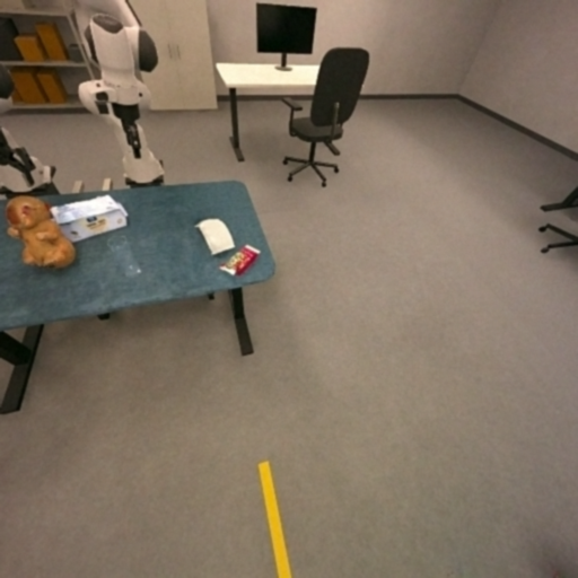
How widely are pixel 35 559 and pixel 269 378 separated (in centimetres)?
110.3

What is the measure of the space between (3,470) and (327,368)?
61.20 inches

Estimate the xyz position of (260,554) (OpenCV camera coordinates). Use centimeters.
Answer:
(-11.4, 105.2, 106.3)

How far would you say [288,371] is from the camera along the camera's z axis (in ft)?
5.060

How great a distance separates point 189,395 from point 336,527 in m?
0.901

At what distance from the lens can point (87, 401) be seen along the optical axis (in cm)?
136.3

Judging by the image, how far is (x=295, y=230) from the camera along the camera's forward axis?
92.57 inches

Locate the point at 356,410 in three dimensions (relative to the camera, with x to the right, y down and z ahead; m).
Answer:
(0.360, 0.650, 1.438)

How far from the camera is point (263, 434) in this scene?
1332 millimetres

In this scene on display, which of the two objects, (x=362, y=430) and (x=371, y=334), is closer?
(x=362, y=430)

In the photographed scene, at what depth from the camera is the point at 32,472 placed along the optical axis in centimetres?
116.8

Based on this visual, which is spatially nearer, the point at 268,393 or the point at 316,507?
the point at 316,507

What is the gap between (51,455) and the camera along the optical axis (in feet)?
3.972

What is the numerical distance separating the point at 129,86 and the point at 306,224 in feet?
5.787

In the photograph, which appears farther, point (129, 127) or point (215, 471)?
point (215, 471)

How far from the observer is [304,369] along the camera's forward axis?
5.113 ft

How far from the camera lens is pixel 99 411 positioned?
1338 mm

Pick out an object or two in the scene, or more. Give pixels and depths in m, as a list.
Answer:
- wipes packet (70, 216): 0.984 m
- pink snack bag (247, 252): 1.010 m
- white pouch (218, 238): 1.045 m
- brown capybara plush (43, 236): 0.838 m
